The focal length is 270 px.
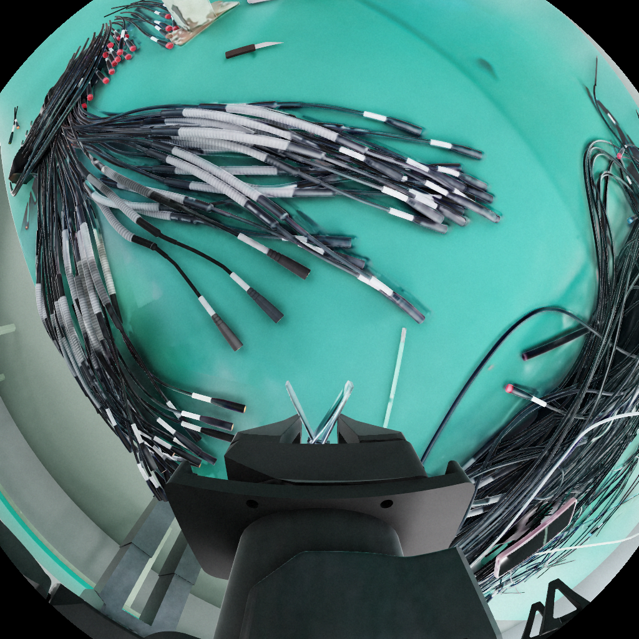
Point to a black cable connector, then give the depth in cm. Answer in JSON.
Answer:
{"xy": [233, 342], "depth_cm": 21.6}

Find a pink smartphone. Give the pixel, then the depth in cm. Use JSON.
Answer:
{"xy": [526, 543], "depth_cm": 20.8}

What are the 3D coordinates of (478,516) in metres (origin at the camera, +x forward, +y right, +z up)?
(0.221, 0.189, -0.234)

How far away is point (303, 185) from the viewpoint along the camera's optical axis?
19.8cm

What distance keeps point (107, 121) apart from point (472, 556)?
0.707m

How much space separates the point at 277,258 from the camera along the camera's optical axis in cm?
20.2

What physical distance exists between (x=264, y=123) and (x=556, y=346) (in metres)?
0.359

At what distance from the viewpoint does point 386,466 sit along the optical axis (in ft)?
0.257

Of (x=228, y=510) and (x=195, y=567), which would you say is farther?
(x=195, y=567)

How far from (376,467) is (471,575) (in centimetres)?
4.8

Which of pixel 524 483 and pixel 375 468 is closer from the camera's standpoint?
pixel 375 468

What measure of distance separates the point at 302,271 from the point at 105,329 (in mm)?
198

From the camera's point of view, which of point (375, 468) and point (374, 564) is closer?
point (374, 564)

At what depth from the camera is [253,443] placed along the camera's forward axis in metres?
0.091

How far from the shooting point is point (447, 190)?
0.195 m

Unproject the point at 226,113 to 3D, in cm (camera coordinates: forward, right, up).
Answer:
(16.1, -7.4, 16.2)

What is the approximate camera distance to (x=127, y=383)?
0.205m

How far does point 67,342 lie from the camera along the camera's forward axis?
216 millimetres

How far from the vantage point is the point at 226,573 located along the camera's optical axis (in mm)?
74
